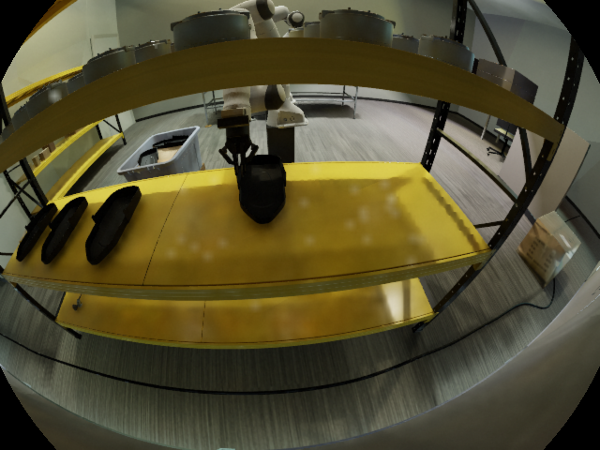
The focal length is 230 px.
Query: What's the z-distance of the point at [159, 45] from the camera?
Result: 26.5 cm from the camera.
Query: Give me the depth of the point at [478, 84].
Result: Around 19.5 cm.
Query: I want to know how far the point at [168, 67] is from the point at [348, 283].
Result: About 48.0 cm, straight-line.
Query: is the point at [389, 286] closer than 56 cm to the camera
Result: Nope
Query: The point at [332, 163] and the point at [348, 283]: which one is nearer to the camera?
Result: Going with the point at [348, 283].
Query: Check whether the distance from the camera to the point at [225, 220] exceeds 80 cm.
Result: Nope
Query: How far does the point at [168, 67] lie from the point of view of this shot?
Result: It's roughly 16.2 cm from the lens.
